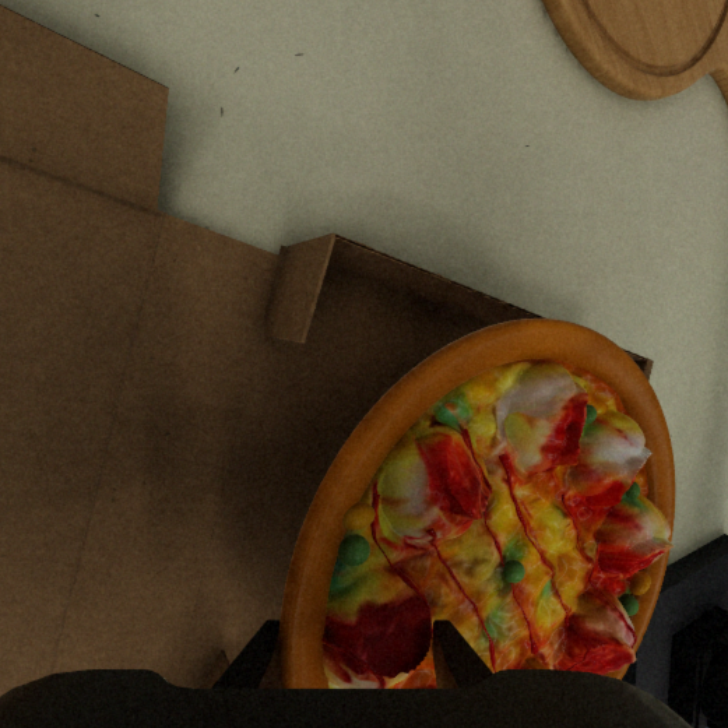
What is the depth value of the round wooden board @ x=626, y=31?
0.240 metres
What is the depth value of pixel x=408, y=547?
0.132 metres
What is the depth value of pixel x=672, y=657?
0.327 metres
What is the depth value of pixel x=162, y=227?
0.148 metres
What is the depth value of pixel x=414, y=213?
0.201 metres
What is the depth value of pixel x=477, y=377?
0.138 metres
